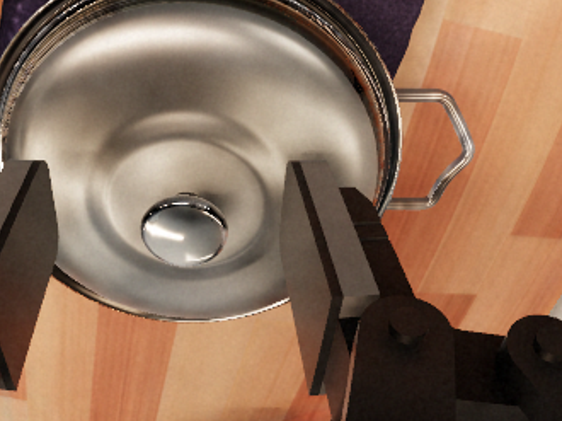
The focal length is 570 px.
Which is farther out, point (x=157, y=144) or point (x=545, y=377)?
Point (x=157, y=144)

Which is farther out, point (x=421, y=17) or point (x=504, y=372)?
Point (x=421, y=17)

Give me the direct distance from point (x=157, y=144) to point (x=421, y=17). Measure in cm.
Approximately 9.2 centimetres

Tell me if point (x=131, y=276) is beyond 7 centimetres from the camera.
Yes

